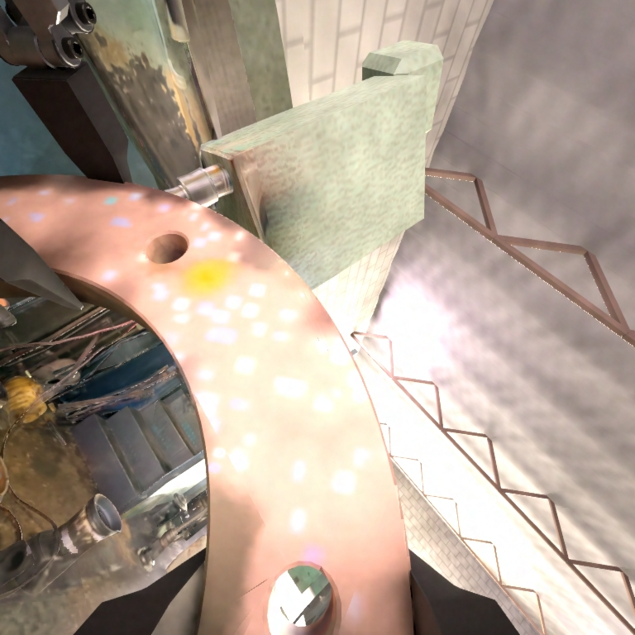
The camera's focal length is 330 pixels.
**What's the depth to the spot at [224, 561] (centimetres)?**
It's roughly 7.0 cm from the lens.

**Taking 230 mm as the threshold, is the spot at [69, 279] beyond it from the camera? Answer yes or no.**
No.

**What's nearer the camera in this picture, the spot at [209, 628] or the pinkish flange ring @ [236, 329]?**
The closer one is the spot at [209, 628].

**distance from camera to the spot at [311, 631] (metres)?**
Depth: 0.076 m.

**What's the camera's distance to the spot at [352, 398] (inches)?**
That's 3.5 in.

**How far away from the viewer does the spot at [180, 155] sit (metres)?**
It's roughly 0.784 m from the lens.

